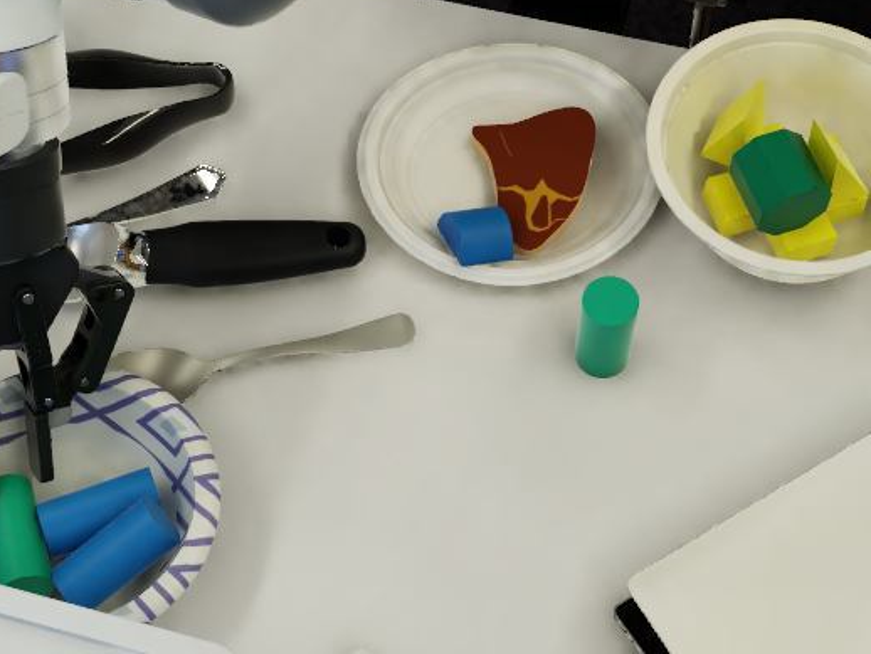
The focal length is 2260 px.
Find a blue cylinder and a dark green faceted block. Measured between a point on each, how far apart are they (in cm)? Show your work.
Blue cylinder: pixel (140, 542), depth ≈ 107.4 cm
Dark green faceted block: pixel (779, 199), depth ≈ 114.1 cm
Offset in the image plane ≈ 35.8 cm
Depth offset = 114.1 - 107.4 = 6.7 cm
Distance = √(offset in the image plane² + depth offset²) = √(35.8² + 6.7²) = 36.4 cm
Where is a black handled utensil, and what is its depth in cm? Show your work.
Location: (264, 242)
Edge pixels: (216, 220), (216, 287)
Apparent size = 287 - 220 = 67 px
True size ≈ 3.5 cm
Distance from the camera = focal length × true size / apparent size = 2260 × 3.5 / 67 = 118.1 cm
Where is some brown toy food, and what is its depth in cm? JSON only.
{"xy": [542, 209], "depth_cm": 119.2}
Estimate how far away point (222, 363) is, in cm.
116.1
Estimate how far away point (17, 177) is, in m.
1.03
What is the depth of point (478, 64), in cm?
124.2
